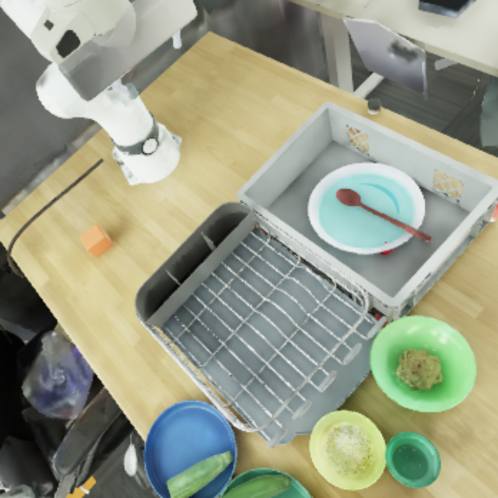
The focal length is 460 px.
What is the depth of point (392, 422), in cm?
78.2
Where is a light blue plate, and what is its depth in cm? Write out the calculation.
Position in the image: (349, 228)
Edge pixels: (307, 208), (424, 208)
Size in pixels = 424 − 307 = 117 px
Real size ≈ 22.9 cm
Distance = focal length × real size ÷ size in pixels = 460 × 22.9 ÷ 117 = 90.0 cm
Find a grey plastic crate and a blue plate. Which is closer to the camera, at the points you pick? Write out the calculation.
Grey plastic crate: pixel (308, 156), depth ≈ 104.9 cm
Blue plate: pixel (203, 432), depth ≈ 87.8 cm
Comparison: 87.8 < 104.9
Closer to the camera: blue plate
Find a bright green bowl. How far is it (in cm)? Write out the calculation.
Position in the image: (451, 358)
Edge pixels: (422, 316), (422, 411)
Size in pixels = 411 − 316 = 95 px
Real size ≈ 15.6 cm
Distance = focal length × real size ÷ size in pixels = 460 × 15.6 ÷ 95 = 75.5 cm
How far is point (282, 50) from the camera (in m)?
1.853
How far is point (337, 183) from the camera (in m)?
1.012
